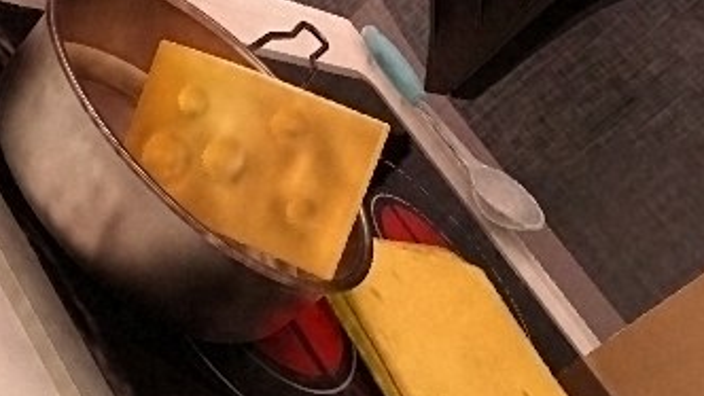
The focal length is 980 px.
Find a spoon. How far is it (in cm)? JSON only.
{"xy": [522, 212], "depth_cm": 45.4}
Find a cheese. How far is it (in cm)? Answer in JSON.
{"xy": [204, 151], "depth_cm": 21.5}
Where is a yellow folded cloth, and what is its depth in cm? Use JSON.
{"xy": [463, 371], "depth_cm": 28.5}
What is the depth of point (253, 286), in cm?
19.8
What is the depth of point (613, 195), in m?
0.519
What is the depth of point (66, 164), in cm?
19.2
